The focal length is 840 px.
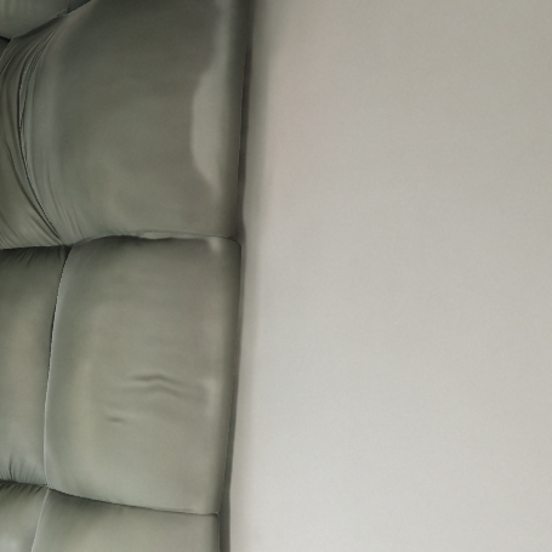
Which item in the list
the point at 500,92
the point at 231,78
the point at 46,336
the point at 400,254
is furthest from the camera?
the point at 46,336

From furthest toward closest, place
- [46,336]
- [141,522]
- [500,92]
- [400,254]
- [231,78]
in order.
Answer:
[46,336] > [231,78] > [141,522] > [400,254] > [500,92]

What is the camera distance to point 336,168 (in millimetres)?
1475

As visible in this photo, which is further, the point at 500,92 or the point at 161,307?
the point at 161,307

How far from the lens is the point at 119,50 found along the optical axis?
1725mm

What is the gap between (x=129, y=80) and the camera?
5.583ft

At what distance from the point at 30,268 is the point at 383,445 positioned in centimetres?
104.9

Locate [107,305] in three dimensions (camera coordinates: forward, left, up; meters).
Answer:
(1.664, 0.336, -0.058)

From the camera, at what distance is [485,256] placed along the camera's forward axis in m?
1.095

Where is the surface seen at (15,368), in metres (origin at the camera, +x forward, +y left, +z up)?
(1.902, 0.600, -0.212)

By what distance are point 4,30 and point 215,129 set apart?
0.711 metres

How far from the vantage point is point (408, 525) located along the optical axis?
1193 mm

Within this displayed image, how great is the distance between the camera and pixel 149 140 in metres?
1.687

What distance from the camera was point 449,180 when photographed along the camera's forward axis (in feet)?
3.868

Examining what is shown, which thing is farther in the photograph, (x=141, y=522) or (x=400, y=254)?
(x=141, y=522)

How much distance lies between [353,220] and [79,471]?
74.8cm

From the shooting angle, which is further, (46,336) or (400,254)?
(46,336)

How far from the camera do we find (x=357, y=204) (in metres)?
1.400

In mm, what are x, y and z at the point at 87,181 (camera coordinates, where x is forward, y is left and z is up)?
(1728, 390, 196)

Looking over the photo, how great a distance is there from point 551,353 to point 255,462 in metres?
0.829

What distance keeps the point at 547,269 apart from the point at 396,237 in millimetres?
324

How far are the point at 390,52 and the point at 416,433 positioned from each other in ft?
1.946

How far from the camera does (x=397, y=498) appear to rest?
1.223 meters
